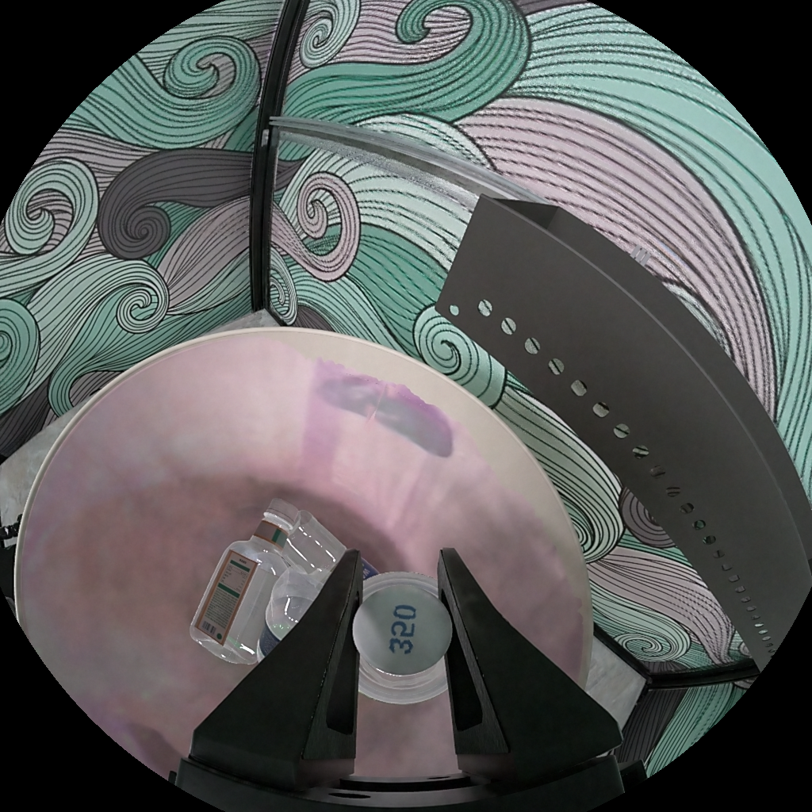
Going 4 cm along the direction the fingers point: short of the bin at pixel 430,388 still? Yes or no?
Yes
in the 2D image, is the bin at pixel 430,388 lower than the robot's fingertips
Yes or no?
No
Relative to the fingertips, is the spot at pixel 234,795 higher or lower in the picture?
Lower
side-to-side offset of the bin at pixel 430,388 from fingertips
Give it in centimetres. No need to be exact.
Right: 2 cm
